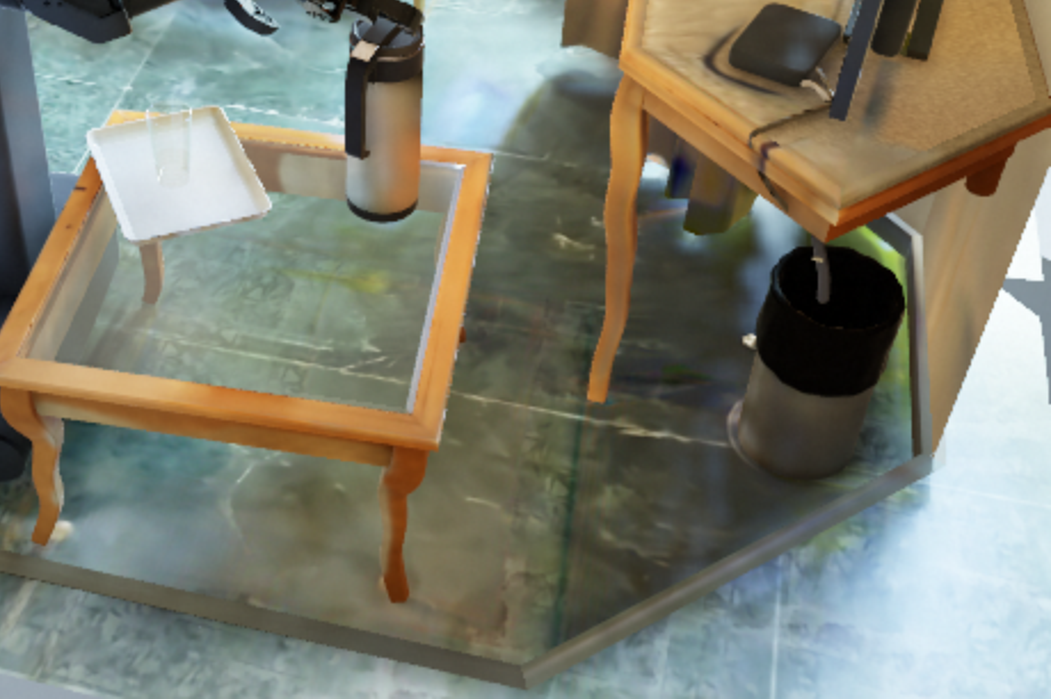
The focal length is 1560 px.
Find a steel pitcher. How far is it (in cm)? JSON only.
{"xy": [378, 101], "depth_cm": 213.7}
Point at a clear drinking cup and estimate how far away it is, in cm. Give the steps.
Location: (177, 142)
Endpoints: (169, 100), (169, 189)
Size in pixels = 189 − 100 = 89 px
Real size ≈ 13.3 cm
Distance from the camera = focal length × real size ÷ size in pixels = 1560 × 13.3 ÷ 89 = 233.1 cm
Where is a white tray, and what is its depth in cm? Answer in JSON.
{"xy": [140, 211], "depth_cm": 229.6}
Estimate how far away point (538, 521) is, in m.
2.332
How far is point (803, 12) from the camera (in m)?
2.091
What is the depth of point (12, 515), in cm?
234.7
